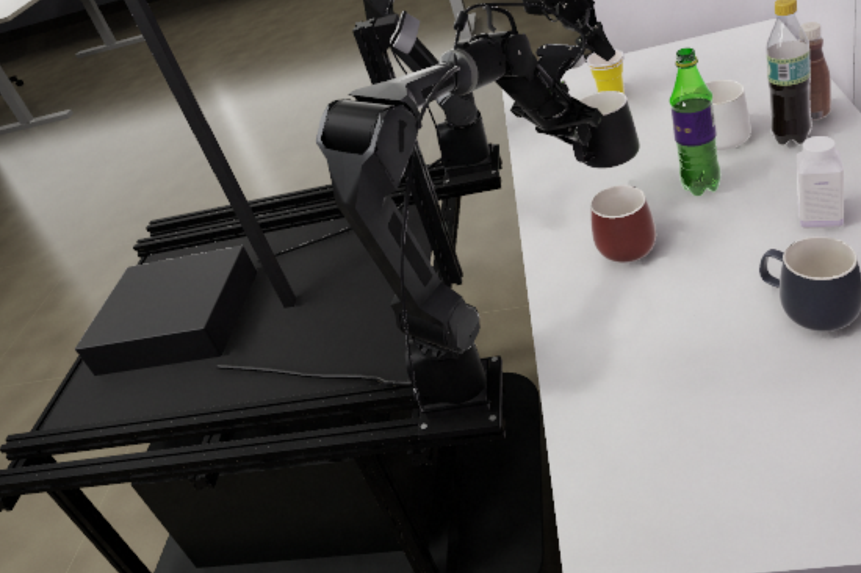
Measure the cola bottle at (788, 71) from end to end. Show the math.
Physical size ≈ 20.4 cm
Endpoints: (785, 15), (792, 139)
Size in pixels = √((792 - 785)² + (139 - 15)²) = 124 px
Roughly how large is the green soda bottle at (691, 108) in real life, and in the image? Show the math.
Physical size ≈ 23.3 cm
Endpoints: (684, 48), (702, 194)
Size in pixels = √((702 - 684)² + (194 - 48)²) = 147 px
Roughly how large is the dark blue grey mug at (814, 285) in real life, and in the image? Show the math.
Physical size ≈ 11.4 cm
Endpoints: (800, 239), (829, 331)
Size in pixels = √((829 - 800)² + (331 - 239)²) = 96 px
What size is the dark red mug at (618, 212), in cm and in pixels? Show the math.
Physical size ≈ 11.6 cm
Endpoints: (612, 186), (631, 261)
Size in pixels = √((631 - 612)² + (261 - 186)²) = 77 px
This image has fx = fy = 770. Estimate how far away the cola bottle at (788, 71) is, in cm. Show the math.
Distance = focal length · physical size / size in pixels = 770 · 20.4 / 124 = 126.7 cm
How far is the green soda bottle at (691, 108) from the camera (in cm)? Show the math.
Distance = focal length · physical size / size in pixels = 770 · 23.3 / 147 = 122.0 cm
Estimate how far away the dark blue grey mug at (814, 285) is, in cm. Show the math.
Distance = focal length · physical size / size in pixels = 770 · 11.4 / 96 = 91.4 cm
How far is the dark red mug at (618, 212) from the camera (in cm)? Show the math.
Distance = focal length · physical size / size in pixels = 770 · 11.6 / 77 = 116.0 cm
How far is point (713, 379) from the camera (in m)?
0.927
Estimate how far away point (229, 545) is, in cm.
151.8
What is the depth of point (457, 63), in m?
0.911
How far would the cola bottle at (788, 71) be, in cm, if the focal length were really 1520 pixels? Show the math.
Distance = focal length · physical size / size in pixels = 1520 · 20.4 / 124 = 250.1 cm
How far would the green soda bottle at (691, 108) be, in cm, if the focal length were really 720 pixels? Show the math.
Distance = focal length · physical size / size in pixels = 720 · 23.3 / 147 = 114.1 cm
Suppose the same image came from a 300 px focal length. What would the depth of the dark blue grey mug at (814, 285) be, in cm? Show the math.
Distance = focal length · physical size / size in pixels = 300 · 11.4 / 96 = 35.6 cm
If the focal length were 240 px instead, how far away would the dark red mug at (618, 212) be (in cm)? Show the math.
Distance = focal length · physical size / size in pixels = 240 · 11.6 / 77 = 36.2 cm
